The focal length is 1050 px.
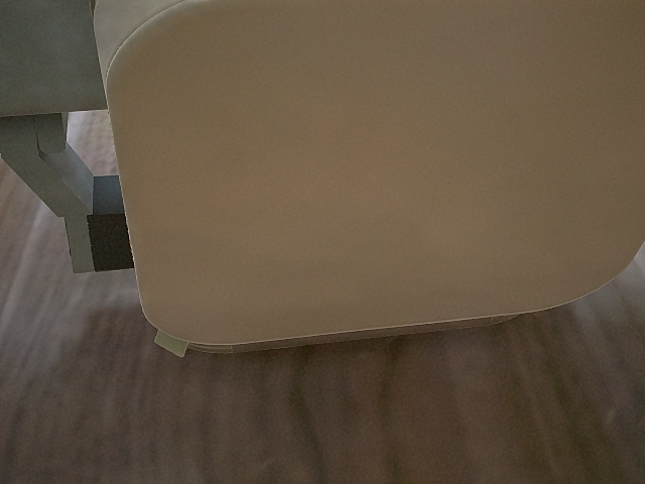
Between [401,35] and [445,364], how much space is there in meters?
0.11

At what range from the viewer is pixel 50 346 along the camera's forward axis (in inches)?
9.73

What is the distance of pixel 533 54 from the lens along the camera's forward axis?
0.498ft

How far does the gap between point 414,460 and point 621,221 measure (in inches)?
2.52

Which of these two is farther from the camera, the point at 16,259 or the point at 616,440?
the point at 16,259

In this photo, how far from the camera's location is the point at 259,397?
0.761ft

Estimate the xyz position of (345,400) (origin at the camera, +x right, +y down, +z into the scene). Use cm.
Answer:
(0.5, 3.5, 23.1)

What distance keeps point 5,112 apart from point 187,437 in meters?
0.08

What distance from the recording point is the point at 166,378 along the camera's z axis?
0.24 metres

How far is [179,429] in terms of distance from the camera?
0.22 meters

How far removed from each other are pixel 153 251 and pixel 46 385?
71mm

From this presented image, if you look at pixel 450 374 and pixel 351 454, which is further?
pixel 450 374

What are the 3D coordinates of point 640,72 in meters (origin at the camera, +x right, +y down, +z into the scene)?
(0.048, -0.026, 0.159)

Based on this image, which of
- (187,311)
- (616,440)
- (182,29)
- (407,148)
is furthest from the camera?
(616,440)

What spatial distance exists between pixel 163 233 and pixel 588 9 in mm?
77

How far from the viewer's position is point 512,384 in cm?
23.5

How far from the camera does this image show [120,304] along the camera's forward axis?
0.26 meters

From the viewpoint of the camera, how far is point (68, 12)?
0.20 metres

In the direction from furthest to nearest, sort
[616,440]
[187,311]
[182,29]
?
[616,440] > [187,311] > [182,29]

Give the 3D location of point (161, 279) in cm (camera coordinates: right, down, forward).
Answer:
(-2.9, 0.7, 18.9)

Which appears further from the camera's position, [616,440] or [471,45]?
[616,440]

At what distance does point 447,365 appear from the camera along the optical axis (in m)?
0.24

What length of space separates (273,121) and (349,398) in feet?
0.31
